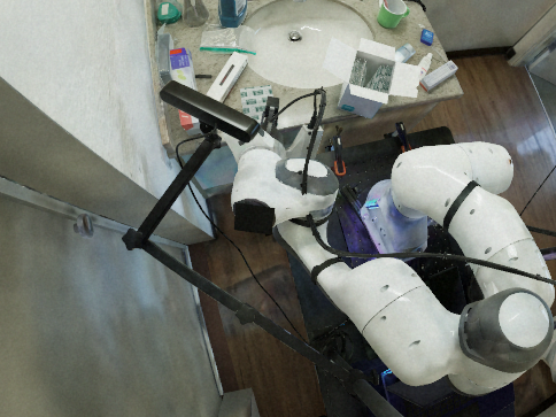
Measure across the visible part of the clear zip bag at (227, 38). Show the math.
True span ≈ 16.3 cm
Edge pixels: (201, 38), (256, 40)
Apparent span = sqrt((256 - 201)^2 + (40 - 38)^2) = 55 px
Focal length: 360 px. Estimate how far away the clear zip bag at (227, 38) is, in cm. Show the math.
Distance = focal length * true span / apparent span = 360 * 16.3 / 55 = 106.7 cm
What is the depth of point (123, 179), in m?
0.535
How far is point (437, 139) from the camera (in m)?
1.024
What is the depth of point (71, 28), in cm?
38.5
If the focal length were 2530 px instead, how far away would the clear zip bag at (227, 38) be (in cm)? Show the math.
Distance = focal length * true span / apparent span = 2530 * 16.3 / 55 = 749.8 cm
